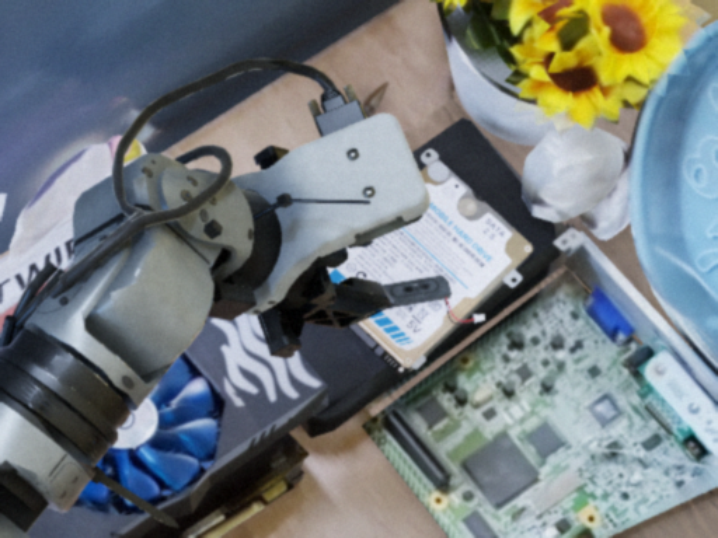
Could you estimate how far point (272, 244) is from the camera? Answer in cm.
123 centimeters
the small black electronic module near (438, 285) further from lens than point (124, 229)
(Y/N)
Y
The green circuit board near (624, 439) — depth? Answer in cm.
139 centimeters
